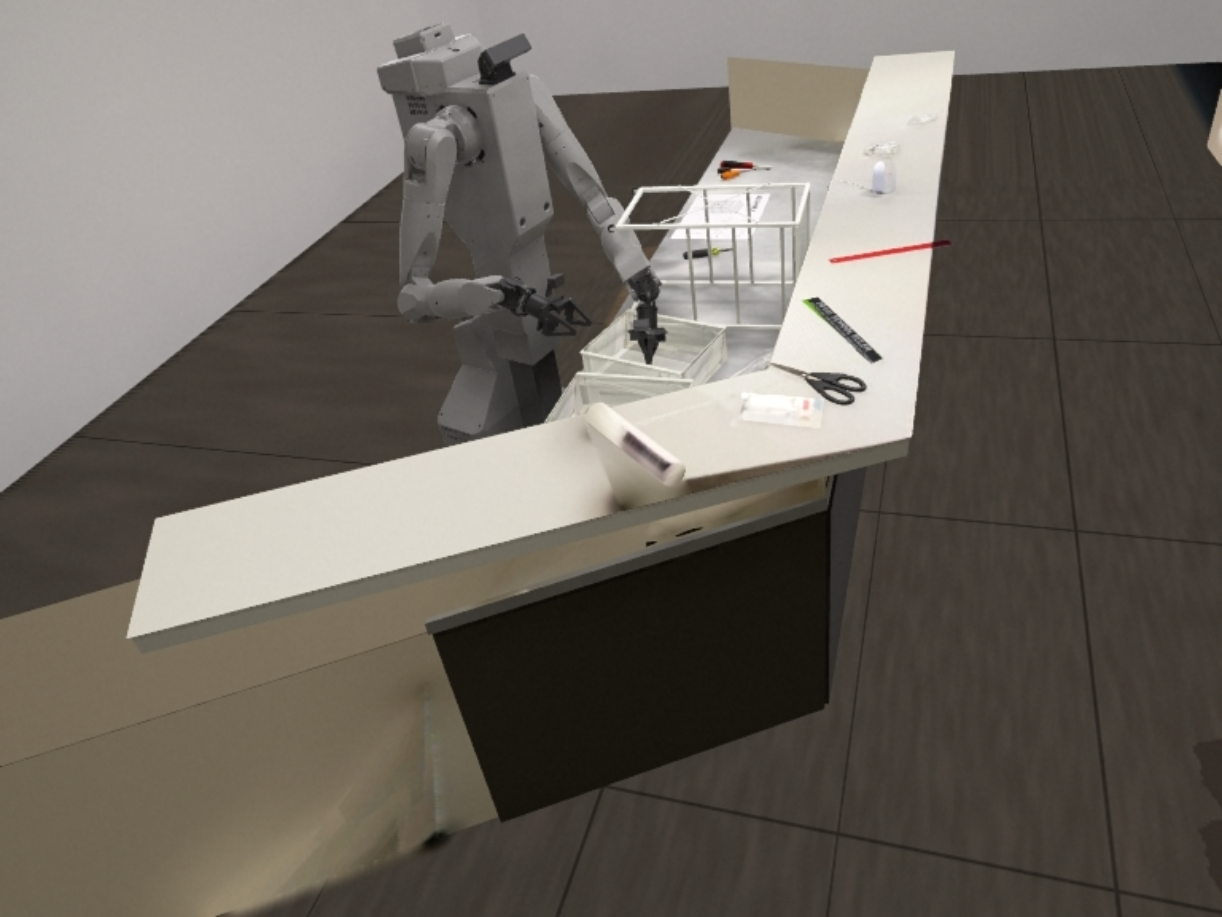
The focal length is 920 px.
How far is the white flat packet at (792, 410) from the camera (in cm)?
181.8
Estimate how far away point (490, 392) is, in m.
3.198
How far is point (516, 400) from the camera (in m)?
3.275
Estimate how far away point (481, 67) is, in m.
2.509
